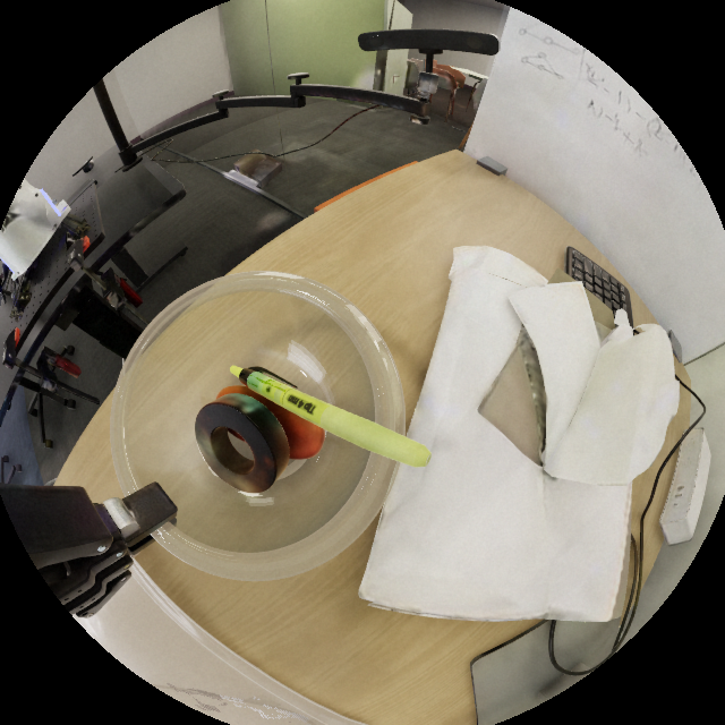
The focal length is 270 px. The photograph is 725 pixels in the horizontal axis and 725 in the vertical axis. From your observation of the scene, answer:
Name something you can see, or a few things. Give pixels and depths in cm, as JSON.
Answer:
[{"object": "yellow-green pen", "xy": [375, 442], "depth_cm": 10.7}]

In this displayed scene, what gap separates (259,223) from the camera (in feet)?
4.009

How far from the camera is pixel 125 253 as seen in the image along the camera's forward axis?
0.814 meters

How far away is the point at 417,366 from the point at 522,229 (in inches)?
11.44

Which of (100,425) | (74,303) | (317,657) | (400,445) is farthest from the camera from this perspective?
(74,303)

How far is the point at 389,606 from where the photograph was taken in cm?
11.8

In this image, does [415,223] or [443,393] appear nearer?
[443,393]

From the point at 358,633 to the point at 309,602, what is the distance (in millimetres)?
53

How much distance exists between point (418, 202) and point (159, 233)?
5.718 ft

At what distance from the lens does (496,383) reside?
0.627ft

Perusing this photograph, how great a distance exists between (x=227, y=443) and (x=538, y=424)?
0.773ft

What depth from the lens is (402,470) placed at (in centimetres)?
16.4

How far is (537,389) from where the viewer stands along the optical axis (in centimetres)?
18.7

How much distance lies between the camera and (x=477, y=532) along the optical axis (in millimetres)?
141

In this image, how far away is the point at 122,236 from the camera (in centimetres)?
24.5

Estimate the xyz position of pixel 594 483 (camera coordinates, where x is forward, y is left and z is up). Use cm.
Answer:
(10.1, -13.5, -7.0)

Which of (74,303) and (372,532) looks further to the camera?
(74,303)

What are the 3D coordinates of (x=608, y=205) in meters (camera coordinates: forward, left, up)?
(0.275, -0.455, 0.290)
